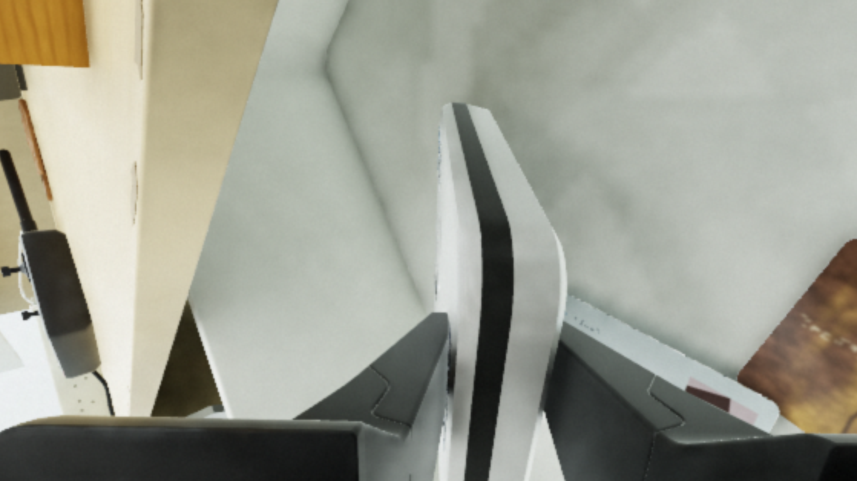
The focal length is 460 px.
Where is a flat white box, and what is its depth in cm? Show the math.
Location: (499, 333)
Edge pixels: (449, 320), (562, 320)
Size in the image = 562 - 449 = 113 px
True size ≈ 2.1 cm
Depth = focal length · true size / size in the image = 460 · 2.1 / 113 = 8.5 cm
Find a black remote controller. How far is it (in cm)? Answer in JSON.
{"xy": [63, 288], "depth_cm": 50.5}
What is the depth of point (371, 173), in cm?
27.4
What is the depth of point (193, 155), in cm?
9.1
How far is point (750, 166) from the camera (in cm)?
12.9
